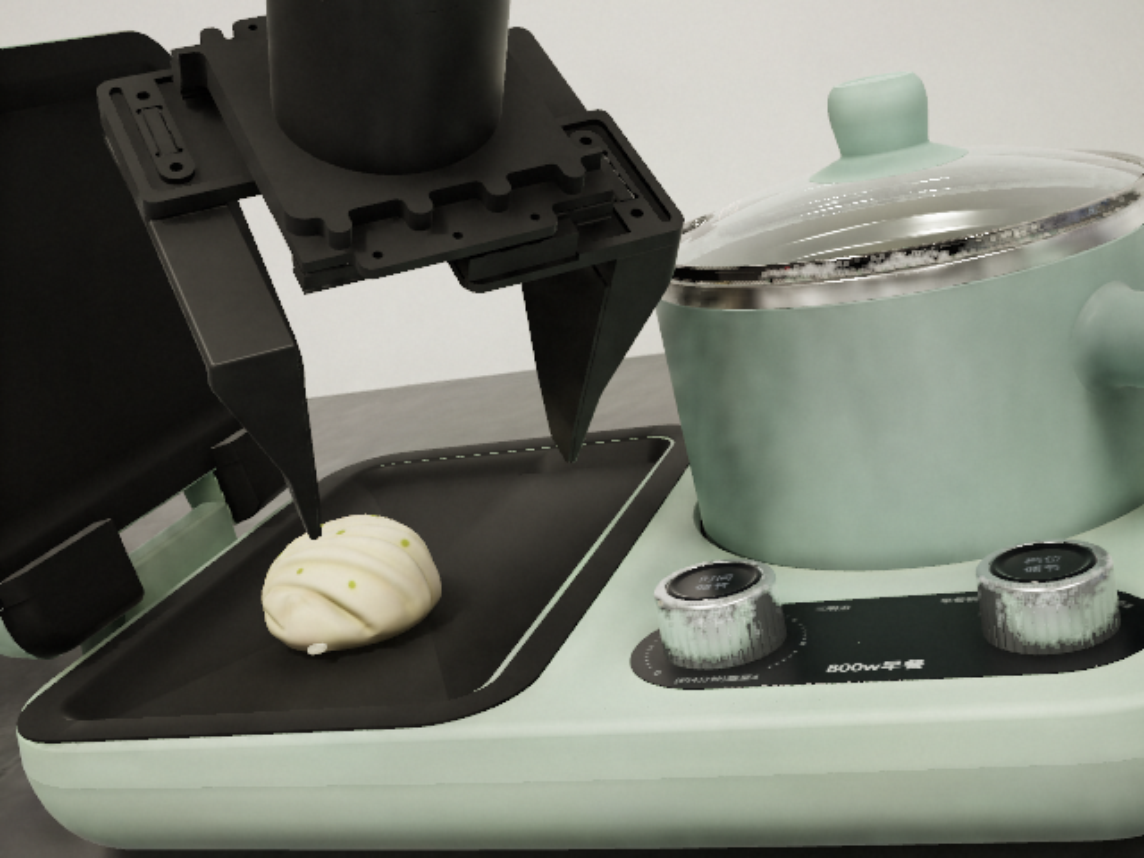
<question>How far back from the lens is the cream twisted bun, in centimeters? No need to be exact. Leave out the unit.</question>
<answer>49</answer>
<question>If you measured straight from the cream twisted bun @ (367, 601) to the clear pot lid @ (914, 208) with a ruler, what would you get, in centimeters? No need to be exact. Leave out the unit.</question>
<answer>20</answer>
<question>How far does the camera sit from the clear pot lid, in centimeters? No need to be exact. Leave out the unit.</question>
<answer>45</answer>
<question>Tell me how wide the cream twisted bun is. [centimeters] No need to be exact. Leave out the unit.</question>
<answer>6</answer>
